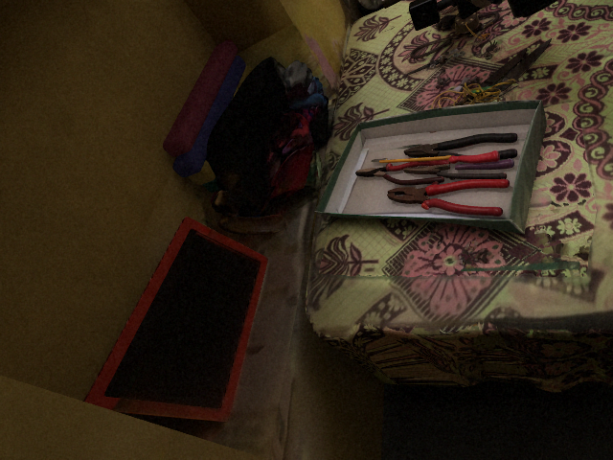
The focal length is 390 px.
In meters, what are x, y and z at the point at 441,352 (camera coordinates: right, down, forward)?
(0.217, 0.197, 0.632)

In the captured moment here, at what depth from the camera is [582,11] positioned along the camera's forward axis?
0.777m

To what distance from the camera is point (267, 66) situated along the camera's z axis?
0.914 m

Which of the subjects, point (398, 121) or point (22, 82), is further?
point (398, 121)

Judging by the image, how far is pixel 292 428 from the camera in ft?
2.165

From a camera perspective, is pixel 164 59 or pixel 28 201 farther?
pixel 164 59

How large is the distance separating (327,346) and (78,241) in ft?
1.636

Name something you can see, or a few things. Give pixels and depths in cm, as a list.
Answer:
- black handled pliers (451,145): 72.8 cm
- crumpled clothes (314,91): 98.5 cm
- red handled pliers (439,189): 68.0 cm

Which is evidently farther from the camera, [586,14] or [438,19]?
[586,14]

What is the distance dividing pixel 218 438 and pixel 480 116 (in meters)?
0.734

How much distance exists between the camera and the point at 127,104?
759 millimetres

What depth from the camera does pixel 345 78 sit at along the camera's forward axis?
111.6 centimetres

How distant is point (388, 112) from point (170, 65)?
19.95 inches

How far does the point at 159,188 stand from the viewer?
2.580 feet

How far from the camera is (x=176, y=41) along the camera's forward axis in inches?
35.77

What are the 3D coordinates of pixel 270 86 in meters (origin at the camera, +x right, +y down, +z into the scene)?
(-0.084, -0.335, 0.916)

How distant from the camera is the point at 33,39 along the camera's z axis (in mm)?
627

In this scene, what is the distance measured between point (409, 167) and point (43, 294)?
2.136ft
